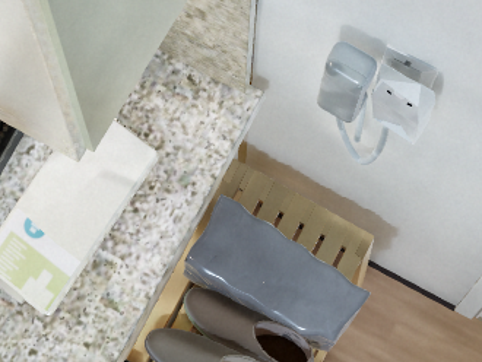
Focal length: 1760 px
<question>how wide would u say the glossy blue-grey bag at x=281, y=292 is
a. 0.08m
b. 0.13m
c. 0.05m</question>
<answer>b</answer>
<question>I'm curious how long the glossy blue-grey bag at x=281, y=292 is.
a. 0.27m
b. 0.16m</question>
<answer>a</answer>
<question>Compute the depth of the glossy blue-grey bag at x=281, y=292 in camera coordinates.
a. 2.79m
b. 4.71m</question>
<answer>a</answer>
